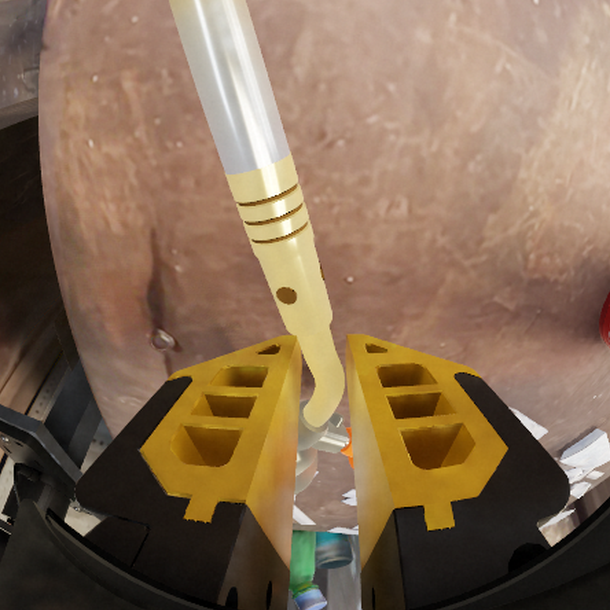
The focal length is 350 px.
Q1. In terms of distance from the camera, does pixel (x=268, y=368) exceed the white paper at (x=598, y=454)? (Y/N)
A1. N.

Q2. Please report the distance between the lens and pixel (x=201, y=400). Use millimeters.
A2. 63 millimeters.

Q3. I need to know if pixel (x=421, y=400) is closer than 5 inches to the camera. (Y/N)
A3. Y.

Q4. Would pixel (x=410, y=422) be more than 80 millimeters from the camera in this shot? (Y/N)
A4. N.

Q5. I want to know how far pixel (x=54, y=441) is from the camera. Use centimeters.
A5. 22.7 centimeters.

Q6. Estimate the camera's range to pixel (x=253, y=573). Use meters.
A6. 0.038 meters.

